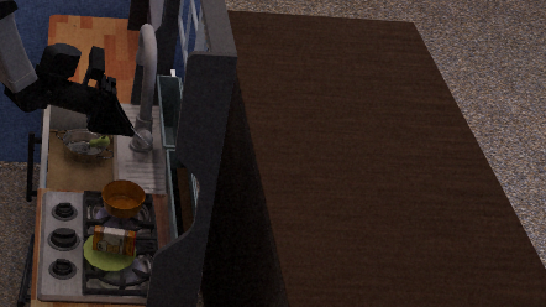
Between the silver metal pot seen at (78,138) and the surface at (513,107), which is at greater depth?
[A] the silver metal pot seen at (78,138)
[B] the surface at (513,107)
[B] the surface at (513,107)
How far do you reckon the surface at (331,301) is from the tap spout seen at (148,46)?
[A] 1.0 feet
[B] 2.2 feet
[B] 2.2 feet
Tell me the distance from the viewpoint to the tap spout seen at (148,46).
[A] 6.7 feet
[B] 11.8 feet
[A] 6.7 feet
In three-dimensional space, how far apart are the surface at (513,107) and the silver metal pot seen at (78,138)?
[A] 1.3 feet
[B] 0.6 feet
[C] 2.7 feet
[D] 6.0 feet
[D] 6.0 feet
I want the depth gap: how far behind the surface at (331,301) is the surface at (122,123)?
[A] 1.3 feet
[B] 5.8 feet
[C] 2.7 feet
[A] 1.3 feet
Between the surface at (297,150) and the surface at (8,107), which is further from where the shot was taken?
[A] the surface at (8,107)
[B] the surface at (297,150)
[A] the surface at (8,107)
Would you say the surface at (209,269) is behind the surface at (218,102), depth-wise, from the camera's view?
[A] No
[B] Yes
[B] Yes
